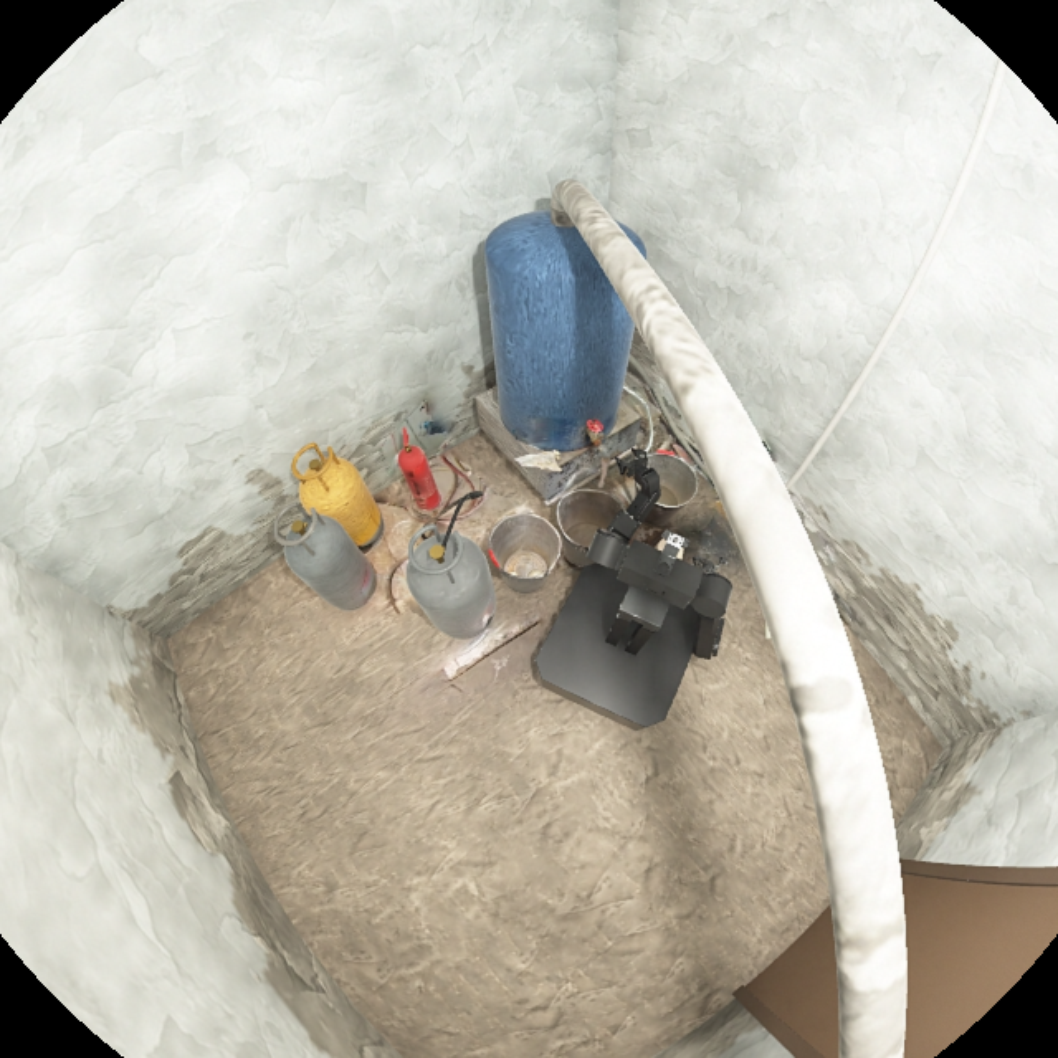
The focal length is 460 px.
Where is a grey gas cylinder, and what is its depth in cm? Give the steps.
Position in the image: (460, 572)
Edges: (417, 603), (485, 557)
Size in pixels = sqrt((485 - 417)^2 + (603 - 557)^2) = 82 px
True size ≈ 32.8 cm
Depth = focal length * true size / size in pixels = 460 * 32.8 / 82 = 184.0 cm
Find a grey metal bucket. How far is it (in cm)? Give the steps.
Position in the image: (533, 533)
Edges: (505, 581), (538, 516)
Size in pixels = sqrt((538 - 505)^2 + (581 - 516)^2) = 73 px
True size ≈ 34.5 cm
Depth = focal length * true size / size in pixels = 460 * 34.5 / 73 = 217.4 cm
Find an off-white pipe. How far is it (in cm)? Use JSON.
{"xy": [848, 400], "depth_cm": 149.3}
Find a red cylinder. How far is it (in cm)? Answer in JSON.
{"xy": [428, 495], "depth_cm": 241.8}
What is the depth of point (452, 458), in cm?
269.9
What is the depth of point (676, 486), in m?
2.418
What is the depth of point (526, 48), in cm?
107.1
